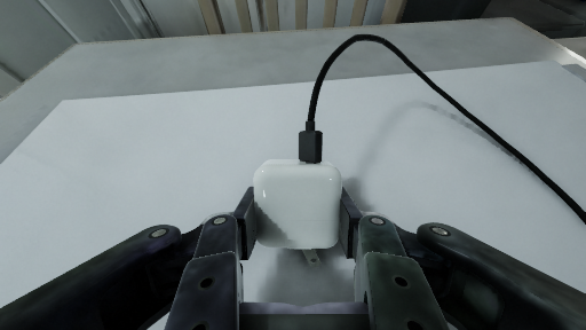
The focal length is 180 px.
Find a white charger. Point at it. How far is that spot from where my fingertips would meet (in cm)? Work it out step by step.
Where the fingertips would meet: pixel (296, 201), depth ≈ 11.5 cm
White charger: pixel (305, 189), depth ≈ 8.8 cm
Forward = object depth - fingertip depth = 8.8 - 11.5 = -2.7 cm
Right of the fingertips ≈ 0.4 cm
Down from the fingertips ≈ -1.1 cm
Total distance = sqrt(forward^2 + right^2 + down^2) = sqrt((-2.7)^2 + 0.4^2 + (-1.1)^2) = 2.9 cm
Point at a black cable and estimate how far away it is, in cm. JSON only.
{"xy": [516, 152], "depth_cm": 14.3}
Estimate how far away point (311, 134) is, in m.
0.093
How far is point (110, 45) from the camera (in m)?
0.309
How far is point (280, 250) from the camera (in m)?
0.120
